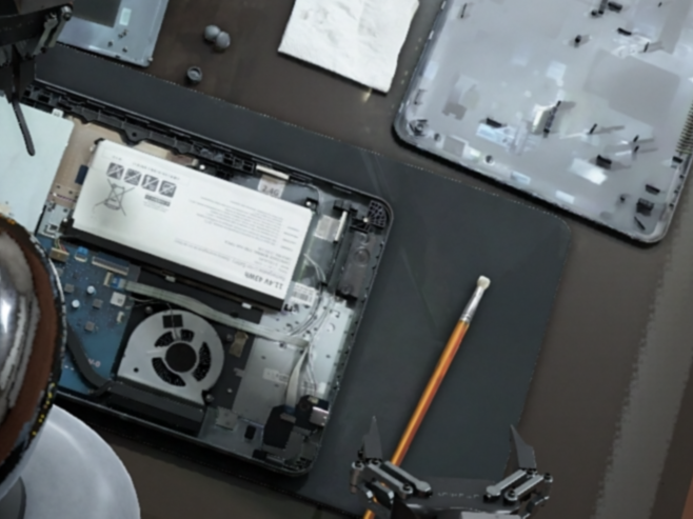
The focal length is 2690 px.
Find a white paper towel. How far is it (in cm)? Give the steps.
Position in the image: (341, 22)
Opposite edges: (296, 0), (404, 40)
Size in pixels = √((404 − 296)² + (40 − 0)²) = 115 px
Actual size ≈ 9.8 cm
Depth = focal length × actual size / size in pixels = 2690 × 9.8 / 115 = 229.2 cm
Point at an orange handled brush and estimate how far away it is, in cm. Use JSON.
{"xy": [468, 317], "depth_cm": 218.7}
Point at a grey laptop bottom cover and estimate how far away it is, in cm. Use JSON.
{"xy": [547, 42], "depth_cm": 230.3}
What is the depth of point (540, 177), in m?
2.256
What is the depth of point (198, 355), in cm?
213.7
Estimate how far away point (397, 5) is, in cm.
229.3
